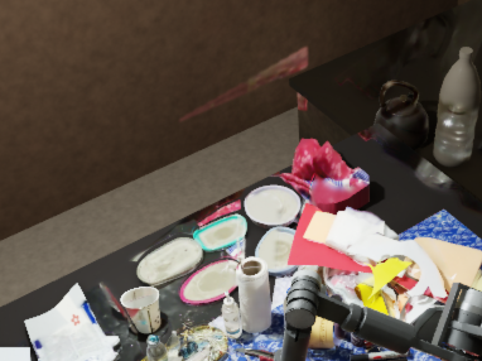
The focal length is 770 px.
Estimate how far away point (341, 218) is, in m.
1.95
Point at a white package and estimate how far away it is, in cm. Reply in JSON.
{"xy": [66, 331], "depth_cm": 184.3}
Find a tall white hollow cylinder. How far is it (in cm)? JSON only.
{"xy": [250, 266], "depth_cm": 179.7}
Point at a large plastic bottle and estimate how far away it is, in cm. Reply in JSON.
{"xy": [453, 131], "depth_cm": 236.0}
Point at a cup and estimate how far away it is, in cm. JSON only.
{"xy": [136, 312], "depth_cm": 182.5}
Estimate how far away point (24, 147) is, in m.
2.99
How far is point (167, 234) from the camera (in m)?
2.13
